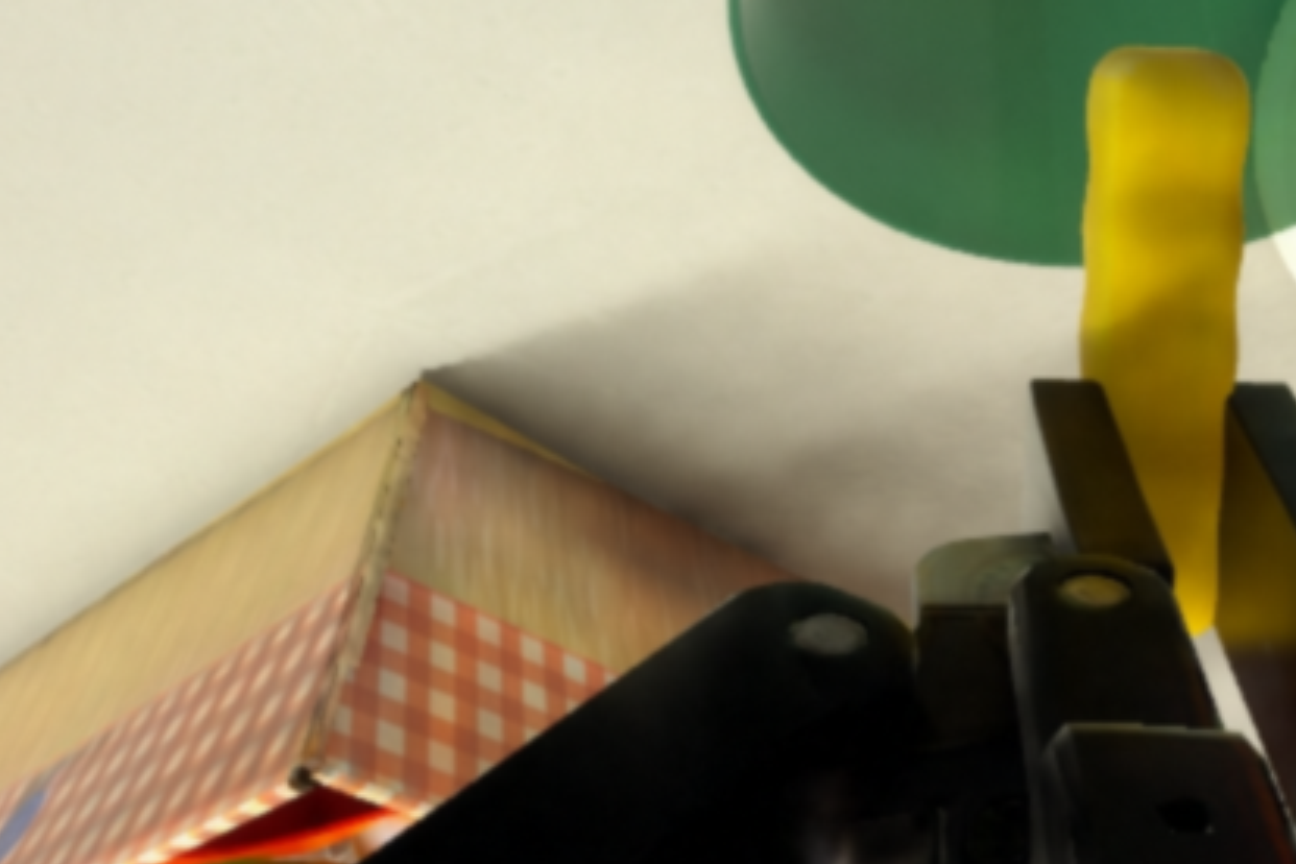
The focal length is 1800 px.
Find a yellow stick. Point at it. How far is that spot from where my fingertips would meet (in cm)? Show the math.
Where the fingertips would meet: pixel (1147, 483), depth ≈ 16.9 cm
Yellow stick: pixel (1169, 230), depth ≈ 15.9 cm
Ahead = object depth - fingertip depth = 15.9 - 16.9 = -1.0 cm
Right of the fingertips ≈ 0.0 cm
Down from the fingertips ≈ -2.4 cm
Distance = sqrt(ahead^2 + right^2 + down^2) = sqrt((-1.0)^2 + 0.0^2 + (-2.4)^2) = 2.6 cm
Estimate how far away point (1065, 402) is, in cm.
16.0
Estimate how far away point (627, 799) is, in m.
0.10
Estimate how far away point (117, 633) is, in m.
0.42
